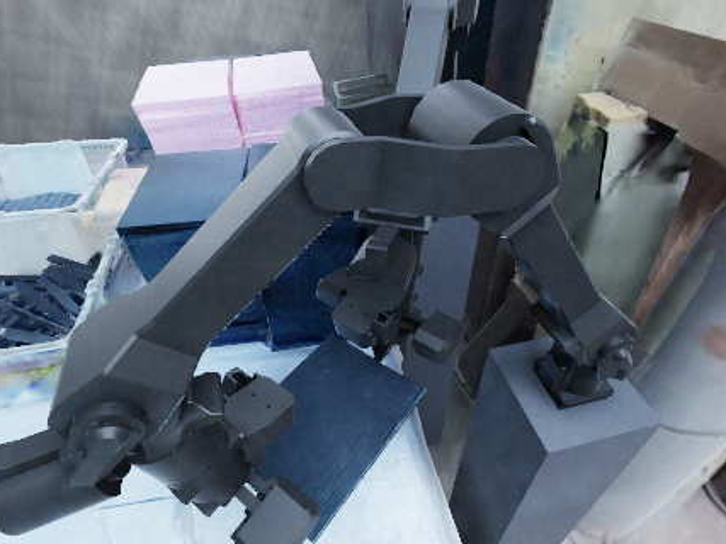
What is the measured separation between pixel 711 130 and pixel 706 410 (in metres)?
0.520

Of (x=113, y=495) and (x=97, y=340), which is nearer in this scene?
(x=97, y=340)

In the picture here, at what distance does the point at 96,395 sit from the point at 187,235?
0.412m

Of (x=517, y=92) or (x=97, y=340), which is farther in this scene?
(x=517, y=92)

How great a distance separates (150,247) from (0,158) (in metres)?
0.834

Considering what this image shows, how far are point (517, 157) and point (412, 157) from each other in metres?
0.052

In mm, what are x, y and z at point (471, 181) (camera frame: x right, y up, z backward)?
(52, 43, -195)

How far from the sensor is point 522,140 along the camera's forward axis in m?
0.199

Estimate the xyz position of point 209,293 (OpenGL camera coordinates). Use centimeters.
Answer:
(-7.8, -1.1, -21.4)

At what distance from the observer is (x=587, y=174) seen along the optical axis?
76.6cm

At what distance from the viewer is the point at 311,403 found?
1.656 ft

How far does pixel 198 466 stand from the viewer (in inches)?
11.66

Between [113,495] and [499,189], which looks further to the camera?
[113,495]

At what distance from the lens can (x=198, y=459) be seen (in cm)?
29.3

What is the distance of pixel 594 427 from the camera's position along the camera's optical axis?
0.443 m

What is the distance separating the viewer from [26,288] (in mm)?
792

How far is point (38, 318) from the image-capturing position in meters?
0.731

